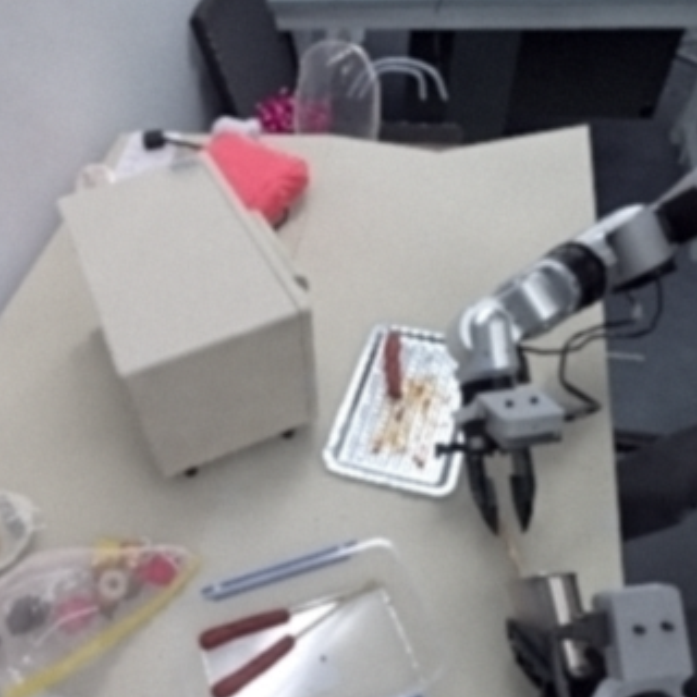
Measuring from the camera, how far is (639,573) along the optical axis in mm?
1394

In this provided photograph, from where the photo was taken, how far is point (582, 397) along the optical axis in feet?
1.853

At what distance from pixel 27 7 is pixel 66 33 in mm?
97

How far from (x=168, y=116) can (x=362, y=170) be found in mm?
554

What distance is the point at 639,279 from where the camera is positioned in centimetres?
66.1

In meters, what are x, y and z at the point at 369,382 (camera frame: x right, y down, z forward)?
(0.020, 0.043, 0.753)

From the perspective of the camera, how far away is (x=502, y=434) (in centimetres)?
51.4

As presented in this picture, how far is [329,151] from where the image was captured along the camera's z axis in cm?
110.1

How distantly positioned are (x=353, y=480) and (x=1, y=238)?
0.604m

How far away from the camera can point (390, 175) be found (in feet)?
3.438

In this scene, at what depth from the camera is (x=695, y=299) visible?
1971mm

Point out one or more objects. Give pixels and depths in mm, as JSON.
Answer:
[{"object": "clear zip bag", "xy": [92, 595], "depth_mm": 506}, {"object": "clear plastic box", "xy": [364, 645], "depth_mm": 542}, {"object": "white toaster oven", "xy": [199, 258], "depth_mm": 629}]

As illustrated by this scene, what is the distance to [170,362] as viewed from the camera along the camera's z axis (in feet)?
1.777

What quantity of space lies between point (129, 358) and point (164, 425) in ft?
0.271

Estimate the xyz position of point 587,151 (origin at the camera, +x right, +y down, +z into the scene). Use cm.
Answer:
(34.4, -28.2, 107.2)
